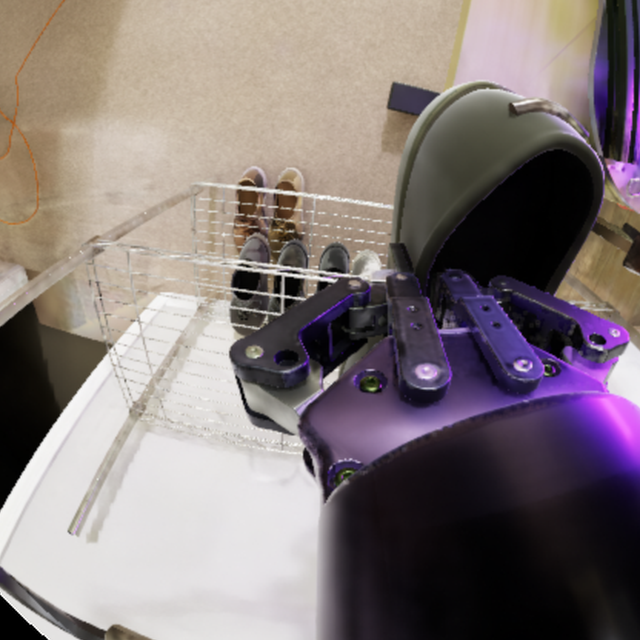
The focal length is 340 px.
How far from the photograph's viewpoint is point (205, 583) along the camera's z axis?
45.1 centimetres

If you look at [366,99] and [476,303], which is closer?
[476,303]

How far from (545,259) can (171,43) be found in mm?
1104

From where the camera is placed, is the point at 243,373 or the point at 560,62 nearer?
the point at 243,373

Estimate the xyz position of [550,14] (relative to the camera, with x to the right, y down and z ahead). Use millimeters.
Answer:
(168, -223, 137)

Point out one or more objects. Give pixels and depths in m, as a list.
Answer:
- wire rack [114, 234]: 0.504 m

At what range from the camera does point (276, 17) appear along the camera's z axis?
660 mm

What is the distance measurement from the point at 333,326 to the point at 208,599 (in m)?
0.60

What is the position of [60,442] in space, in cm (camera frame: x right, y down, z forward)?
(-59.4, 30.5, 60.4)

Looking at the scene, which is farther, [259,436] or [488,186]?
[259,436]

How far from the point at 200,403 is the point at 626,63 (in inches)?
36.92

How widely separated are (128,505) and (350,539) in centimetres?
72.2

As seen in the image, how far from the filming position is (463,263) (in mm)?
184

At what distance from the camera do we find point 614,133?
0.554ft

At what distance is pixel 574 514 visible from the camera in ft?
0.09

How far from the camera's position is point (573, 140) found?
0.08m

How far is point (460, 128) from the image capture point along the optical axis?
0.12 metres

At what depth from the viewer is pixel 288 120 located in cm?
82.8
